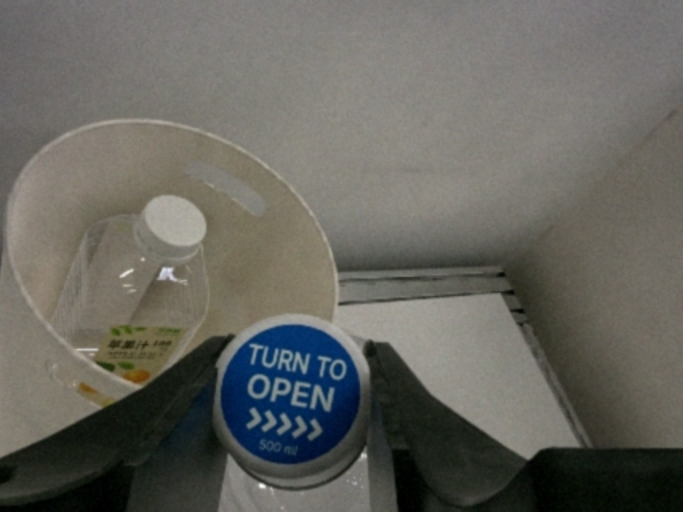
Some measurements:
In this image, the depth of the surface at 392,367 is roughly 4.9 inches.
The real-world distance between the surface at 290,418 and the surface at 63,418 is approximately 11.9 inches.
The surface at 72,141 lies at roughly 15.9 inches from the camera.
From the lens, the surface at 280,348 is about 4.9 inches away.
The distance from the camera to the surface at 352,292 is 31.9 inches.
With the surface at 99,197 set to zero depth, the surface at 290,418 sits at -13.8 inches.
